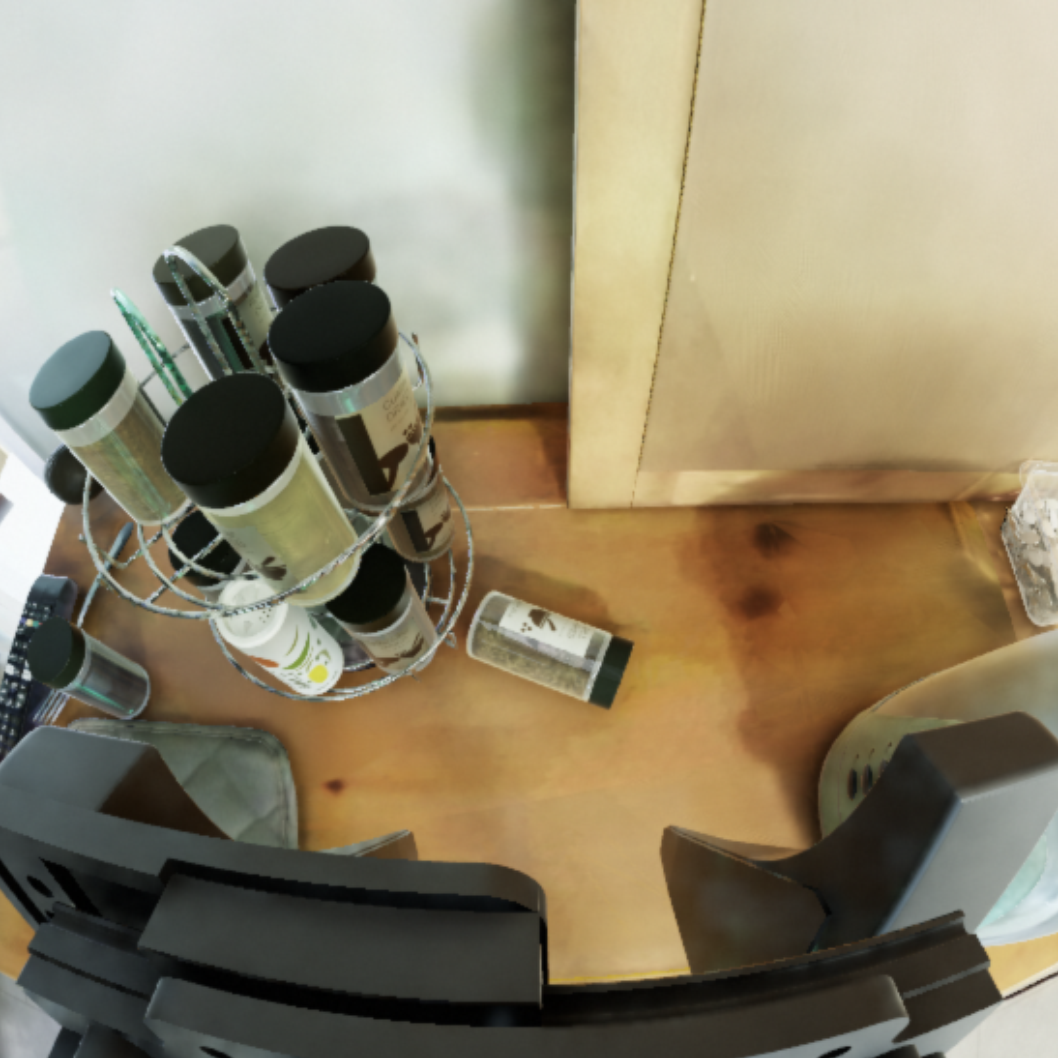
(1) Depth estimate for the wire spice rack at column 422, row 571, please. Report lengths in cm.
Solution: 39.1
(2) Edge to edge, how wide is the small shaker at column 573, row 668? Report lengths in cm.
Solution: 4.1
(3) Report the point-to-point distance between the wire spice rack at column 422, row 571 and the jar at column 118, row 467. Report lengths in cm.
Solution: 21.5
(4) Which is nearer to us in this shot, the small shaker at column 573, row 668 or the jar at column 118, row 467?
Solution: jar
